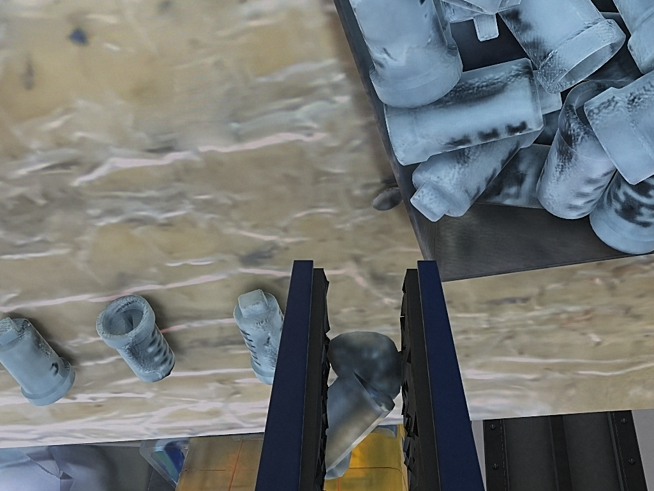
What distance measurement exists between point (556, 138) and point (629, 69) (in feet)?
0.063

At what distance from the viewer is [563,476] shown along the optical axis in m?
0.706

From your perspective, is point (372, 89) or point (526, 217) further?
point (526, 217)

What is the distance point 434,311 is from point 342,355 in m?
0.026

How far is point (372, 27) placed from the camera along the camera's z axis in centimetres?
13.3

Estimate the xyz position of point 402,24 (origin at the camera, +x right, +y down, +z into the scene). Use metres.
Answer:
(0.013, -0.037, 0.132)

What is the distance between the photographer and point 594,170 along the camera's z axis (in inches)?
6.09

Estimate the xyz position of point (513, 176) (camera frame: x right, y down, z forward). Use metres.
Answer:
(0.043, -0.016, 0.178)

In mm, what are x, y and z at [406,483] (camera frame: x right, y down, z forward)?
(148, 440, 1467)

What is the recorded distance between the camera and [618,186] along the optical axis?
16.3 cm

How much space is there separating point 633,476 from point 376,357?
0.621 m

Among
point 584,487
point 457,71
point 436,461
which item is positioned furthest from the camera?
point 584,487

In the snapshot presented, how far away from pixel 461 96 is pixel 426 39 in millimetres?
17

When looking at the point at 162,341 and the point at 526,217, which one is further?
the point at 162,341

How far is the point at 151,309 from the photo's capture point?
0.824 ft

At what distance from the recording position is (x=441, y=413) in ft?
0.391

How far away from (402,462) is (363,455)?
0.244 ft

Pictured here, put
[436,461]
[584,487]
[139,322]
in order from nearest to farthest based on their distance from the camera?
[436,461], [139,322], [584,487]

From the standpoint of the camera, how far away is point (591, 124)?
0.132 meters

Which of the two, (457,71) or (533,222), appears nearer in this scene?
(457,71)

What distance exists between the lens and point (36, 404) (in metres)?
0.277

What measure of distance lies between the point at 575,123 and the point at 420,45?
0.035 metres

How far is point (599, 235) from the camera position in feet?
0.566
